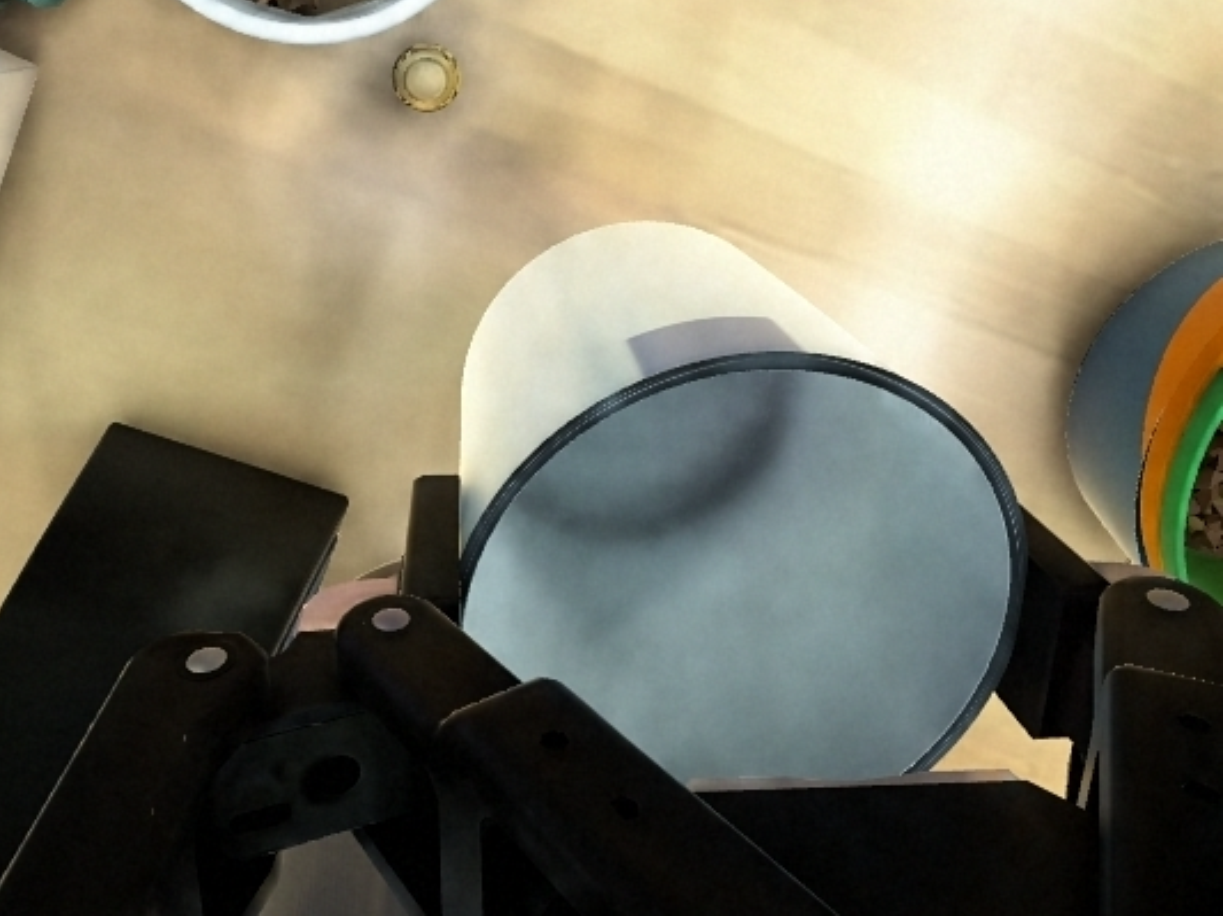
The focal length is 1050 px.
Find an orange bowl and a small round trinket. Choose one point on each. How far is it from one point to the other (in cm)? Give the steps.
Orange bowl: at (1180, 382), depth ≈ 24.8 cm
Small round trinket: at (427, 72), depth ≈ 24.1 cm
Difference in the image plane ≈ 19.1 cm
Depth difference = 24.8 − 24.1 = 0.7 cm
Straight-line distance = √(difference in the image plane² + depth difference²) = √(19.1² + 0.7²) = 19.1 cm
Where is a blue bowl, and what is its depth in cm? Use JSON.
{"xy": [1095, 423], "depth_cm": 28.4}
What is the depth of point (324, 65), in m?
0.261
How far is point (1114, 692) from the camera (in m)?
0.093
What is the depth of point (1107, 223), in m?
0.288
